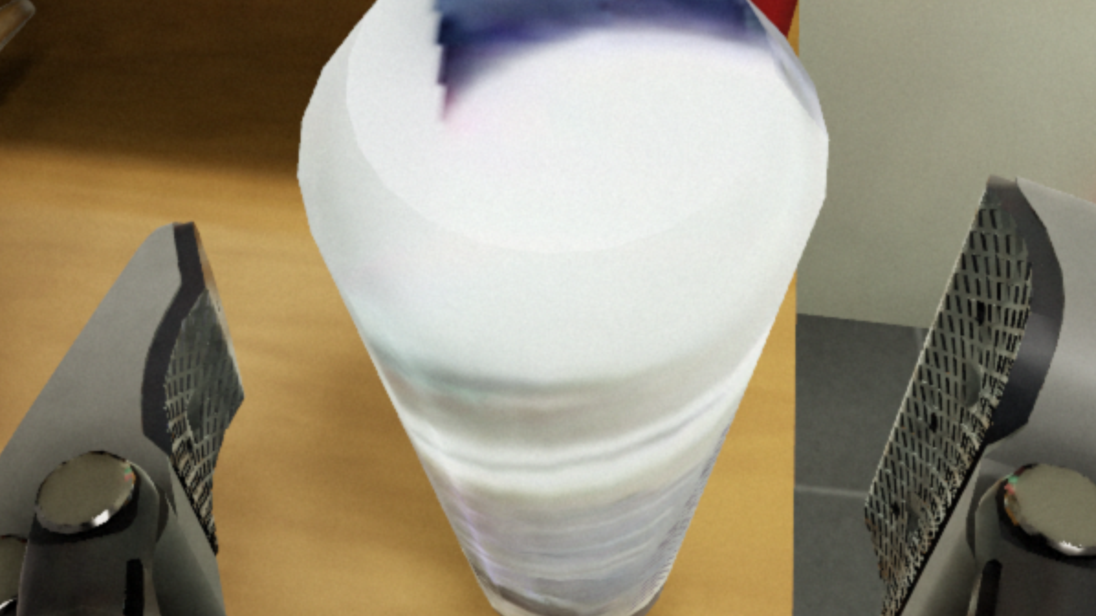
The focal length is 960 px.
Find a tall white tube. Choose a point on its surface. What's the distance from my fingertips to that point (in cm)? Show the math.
Where the fingertips would meet: at (571, 222), depth ≈ 13.2 cm
Tall white tube: at (554, 380), depth ≈ 8.5 cm
Ahead = object depth − fingertip depth = 8.5 − 13.2 = -4.7 cm
Right of the fingertips ≈ -0.3 cm
Down from the fingertips ≈ 1.4 cm
Total distance = √(ahead² + right² + down²) = √((-4.7)² + (-0.3)² + 1.4²) = 4.9 cm
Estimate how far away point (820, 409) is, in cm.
111.9
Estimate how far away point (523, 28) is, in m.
0.092
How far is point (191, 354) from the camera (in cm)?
10.9
